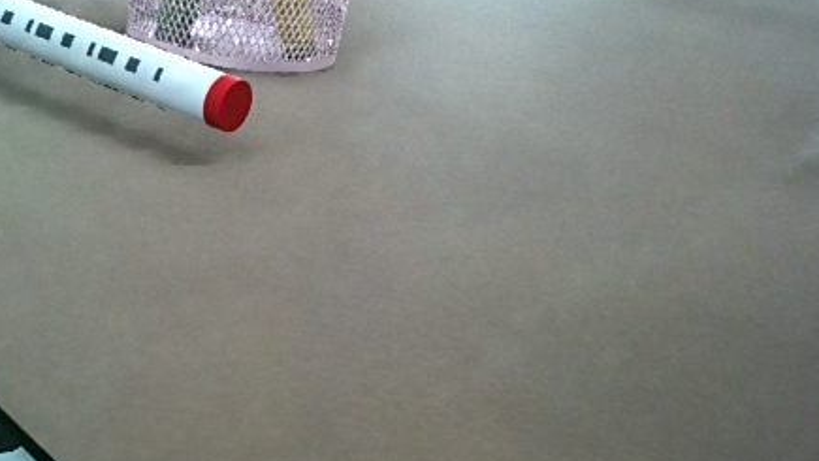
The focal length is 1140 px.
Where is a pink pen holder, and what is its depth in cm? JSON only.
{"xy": [223, 53], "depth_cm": 40.5}
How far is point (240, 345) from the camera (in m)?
0.204
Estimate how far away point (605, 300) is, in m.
0.250
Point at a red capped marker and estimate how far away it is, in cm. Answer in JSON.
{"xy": [213, 91], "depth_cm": 28.7}
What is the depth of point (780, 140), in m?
0.419
